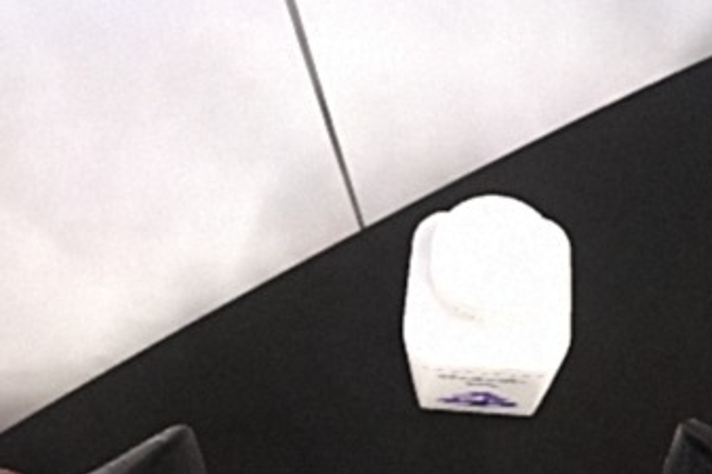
The gripper needs to line up with the white container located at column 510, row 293; what side-to-side move does that take? A rough figure will do. -> 2 cm right
How much does the wrist need to advance for the fingertips to be even with the white container? A rough figure will do. -> around 6 cm
